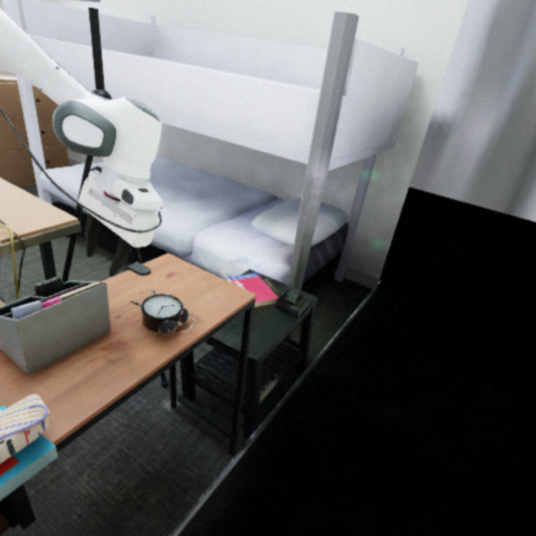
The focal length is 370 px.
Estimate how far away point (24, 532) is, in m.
1.107
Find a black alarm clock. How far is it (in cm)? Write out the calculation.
Location: (163, 319)
Endpoints: (143, 324), (181, 303)
Apparent size = √((181 − 143)² + (324 − 303)²) = 43 px
Actual size ≈ 10.0 cm
Distance = focal length × actual size / apparent size = 370 × 10.0 / 43 = 86.0 cm
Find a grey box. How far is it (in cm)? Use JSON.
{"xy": [72, 319], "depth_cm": 73.8}
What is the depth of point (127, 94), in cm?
183.8
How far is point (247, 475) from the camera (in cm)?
135.8
